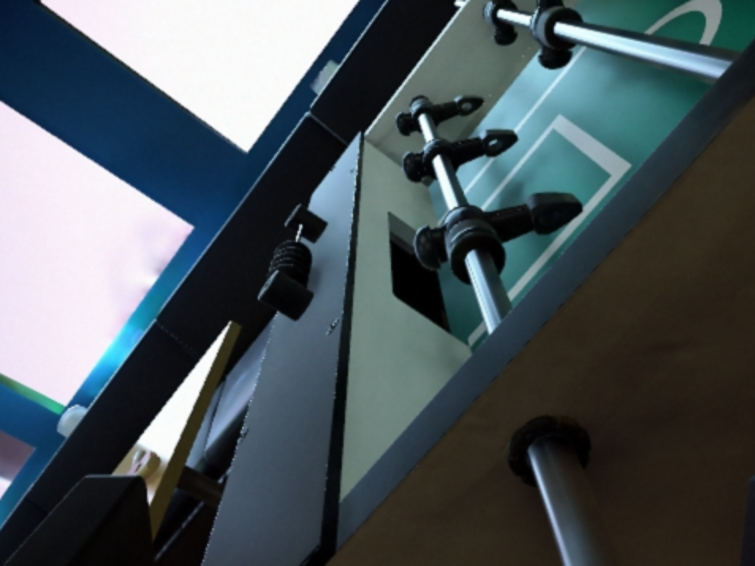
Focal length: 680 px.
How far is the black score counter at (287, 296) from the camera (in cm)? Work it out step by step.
Actual size ≈ 3.5 cm
Edges: (266, 283), (306, 309)
Apparent size = √((306 - 266)² + (309 - 283)²) = 48 px
Depth = focal length · actual size / apparent size = 680 · 3.5 / 48 = 49.6 cm
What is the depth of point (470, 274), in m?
0.374
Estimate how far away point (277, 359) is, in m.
0.488
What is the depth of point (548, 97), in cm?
73.3
